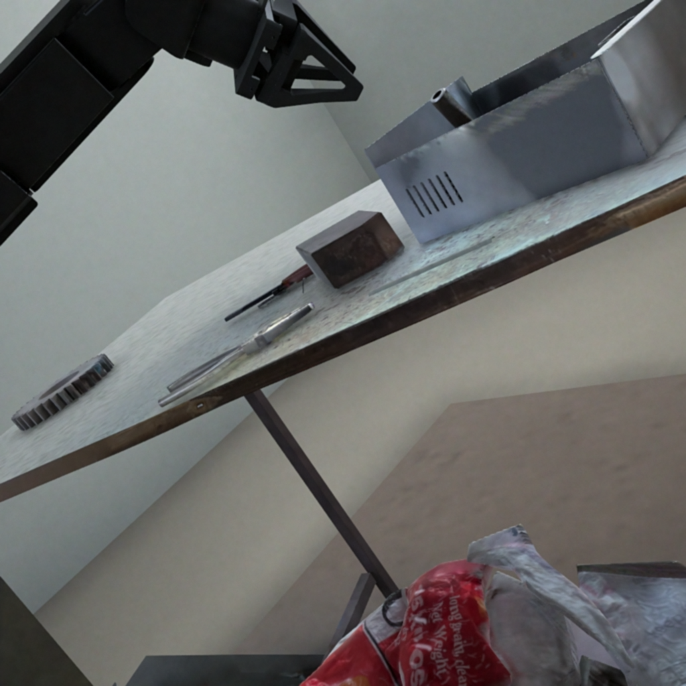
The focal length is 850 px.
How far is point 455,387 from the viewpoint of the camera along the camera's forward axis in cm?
256.1

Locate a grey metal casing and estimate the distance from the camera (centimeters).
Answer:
(524,128), 57.1 centimeters

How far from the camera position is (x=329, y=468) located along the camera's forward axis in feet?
8.423

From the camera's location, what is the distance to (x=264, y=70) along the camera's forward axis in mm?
702

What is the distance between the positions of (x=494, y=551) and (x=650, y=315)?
1.450 m

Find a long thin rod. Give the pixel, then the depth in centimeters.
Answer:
(388, 284), 62.4 centimeters

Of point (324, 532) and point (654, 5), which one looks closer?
point (654, 5)

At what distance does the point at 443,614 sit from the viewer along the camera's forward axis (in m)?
0.988

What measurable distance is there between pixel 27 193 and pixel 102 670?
6.283 feet

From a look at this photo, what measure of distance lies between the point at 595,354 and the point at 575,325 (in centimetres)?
24.6

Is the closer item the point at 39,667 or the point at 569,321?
the point at 39,667

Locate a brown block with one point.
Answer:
(334, 247)

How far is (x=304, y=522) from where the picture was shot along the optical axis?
2.339m

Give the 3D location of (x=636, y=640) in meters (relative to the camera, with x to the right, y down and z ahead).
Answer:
(0.356, 0.361, 1.026)

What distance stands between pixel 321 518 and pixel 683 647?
1366 mm

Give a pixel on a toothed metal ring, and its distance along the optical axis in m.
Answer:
(52, 395), 1.013 m

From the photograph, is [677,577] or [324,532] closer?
[677,577]

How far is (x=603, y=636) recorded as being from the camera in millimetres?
871

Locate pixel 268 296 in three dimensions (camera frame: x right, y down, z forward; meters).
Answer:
(-0.075, -0.047, 0.850)

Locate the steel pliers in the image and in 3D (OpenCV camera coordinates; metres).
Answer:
(285,321), at (-0.047, -0.017, 0.686)

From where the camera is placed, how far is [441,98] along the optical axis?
2.094 ft

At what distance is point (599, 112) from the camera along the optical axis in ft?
1.749
